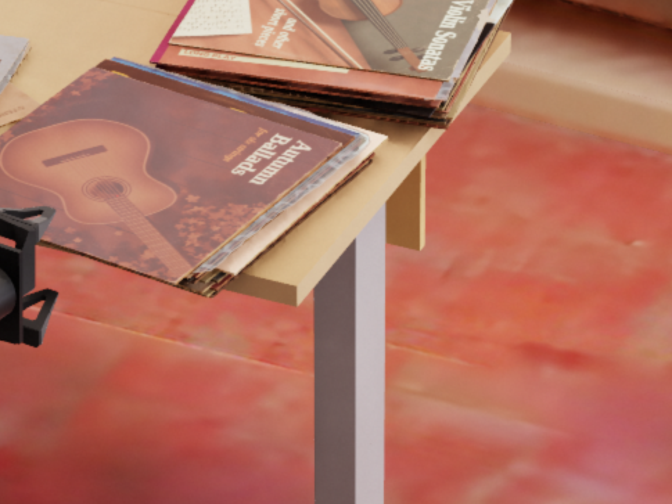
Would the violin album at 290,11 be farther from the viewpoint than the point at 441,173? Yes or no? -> no
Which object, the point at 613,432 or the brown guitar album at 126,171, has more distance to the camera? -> the point at 613,432
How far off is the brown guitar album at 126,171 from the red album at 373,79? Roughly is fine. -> roughly 0.3 meters
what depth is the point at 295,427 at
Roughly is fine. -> roughly 5.3 meters
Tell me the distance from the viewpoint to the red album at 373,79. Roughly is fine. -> roughly 4.5 meters
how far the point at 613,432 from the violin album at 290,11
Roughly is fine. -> roughly 1.0 meters
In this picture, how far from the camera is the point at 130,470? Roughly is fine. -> roughly 5.3 meters
